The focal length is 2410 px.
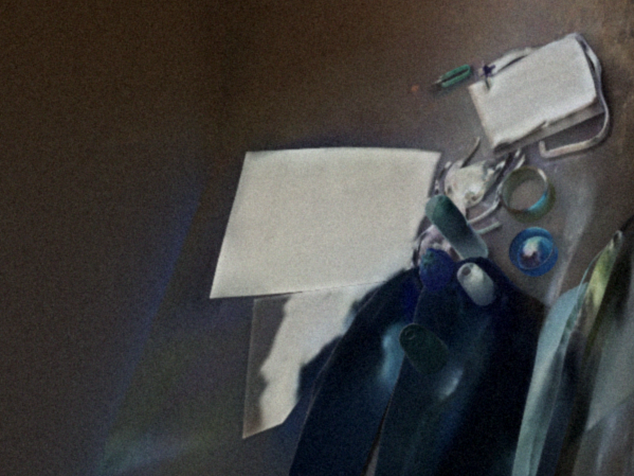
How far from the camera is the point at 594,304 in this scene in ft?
13.696

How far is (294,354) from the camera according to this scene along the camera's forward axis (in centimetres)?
443.6

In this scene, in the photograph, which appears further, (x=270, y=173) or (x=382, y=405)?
(x=270, y=173)

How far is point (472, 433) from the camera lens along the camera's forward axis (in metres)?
4.145

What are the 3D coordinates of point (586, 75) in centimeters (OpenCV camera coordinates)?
(49.3, -29.6, 440.5)

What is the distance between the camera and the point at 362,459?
4255 mm

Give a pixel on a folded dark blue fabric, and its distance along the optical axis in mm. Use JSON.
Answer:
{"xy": [333, 401], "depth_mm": 4278}

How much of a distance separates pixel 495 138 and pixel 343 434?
63.1 cm

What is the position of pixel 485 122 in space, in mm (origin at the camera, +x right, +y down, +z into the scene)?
(312, -214, 4470)

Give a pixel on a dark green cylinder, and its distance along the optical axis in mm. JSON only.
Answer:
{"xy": [428, 355], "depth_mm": 4187}

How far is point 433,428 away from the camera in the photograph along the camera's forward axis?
4.182 metres

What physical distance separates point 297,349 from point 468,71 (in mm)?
620

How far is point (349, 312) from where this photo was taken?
4.427 meters

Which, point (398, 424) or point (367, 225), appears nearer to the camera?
point (398, 424)

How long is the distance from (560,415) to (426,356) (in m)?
0.259

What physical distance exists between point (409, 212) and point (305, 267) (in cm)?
22.2

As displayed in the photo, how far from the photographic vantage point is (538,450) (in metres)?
4.108

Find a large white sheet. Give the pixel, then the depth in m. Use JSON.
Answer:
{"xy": [301, 217], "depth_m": 4.574}

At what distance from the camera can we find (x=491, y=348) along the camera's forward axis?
13.802ft
